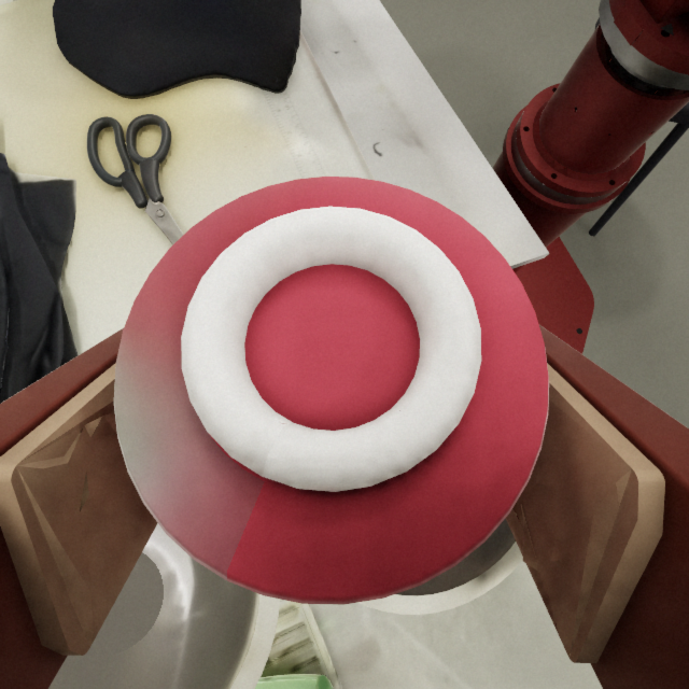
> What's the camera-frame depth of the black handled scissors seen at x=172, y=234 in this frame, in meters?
0.334 m.
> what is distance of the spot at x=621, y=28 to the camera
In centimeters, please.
29.3 cm.
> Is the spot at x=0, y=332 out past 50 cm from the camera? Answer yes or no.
No.
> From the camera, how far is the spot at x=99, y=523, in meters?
0.040 m.
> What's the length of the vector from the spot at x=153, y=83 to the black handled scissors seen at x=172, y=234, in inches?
5.8 in.
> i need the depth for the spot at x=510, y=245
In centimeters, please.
41.8 cm.
